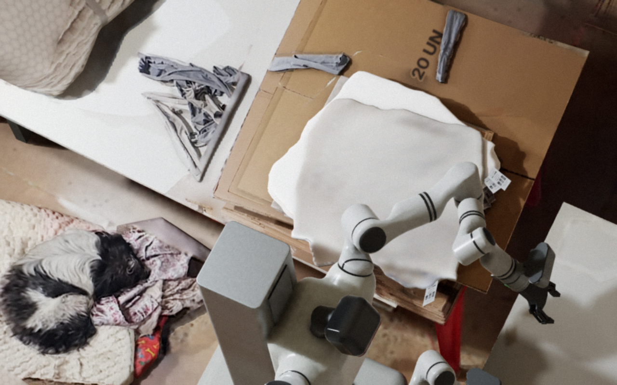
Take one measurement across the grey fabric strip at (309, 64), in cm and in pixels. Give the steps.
Physical span ≈ 20.7 cm
Endpoints: (270, 64), (347, 64)
Apparent span = 347 - 270 = 77 px
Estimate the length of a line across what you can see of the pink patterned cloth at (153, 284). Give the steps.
Physical span ≈ 36.0 cm
Endpoints: (144, 333), (167, 220)
Apparent span = √((167 - 144)² + (333 - 220)²) = 115 px
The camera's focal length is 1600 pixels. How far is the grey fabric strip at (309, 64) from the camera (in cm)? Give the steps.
Distance = focal length × physical span / apparent span = 1600 × 20.7 / 77 = 430.1 cm
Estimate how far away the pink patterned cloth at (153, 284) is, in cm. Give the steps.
Distance = focal length × physical span / apparent span = 1600 × 36.0 / 115 = 500.9 cm
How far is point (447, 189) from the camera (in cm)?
364.7
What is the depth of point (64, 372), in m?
4.802
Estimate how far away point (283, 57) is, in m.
4.285
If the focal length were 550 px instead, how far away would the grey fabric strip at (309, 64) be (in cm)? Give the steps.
Distance = focal length × physical span / apparent span = 550 × 20.7 / 77 = 147.9 cm
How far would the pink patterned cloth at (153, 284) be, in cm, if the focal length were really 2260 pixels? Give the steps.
Distance = focal length × physical span / apparent span = 2260 × 36.0 / 115 = 707.5 cm
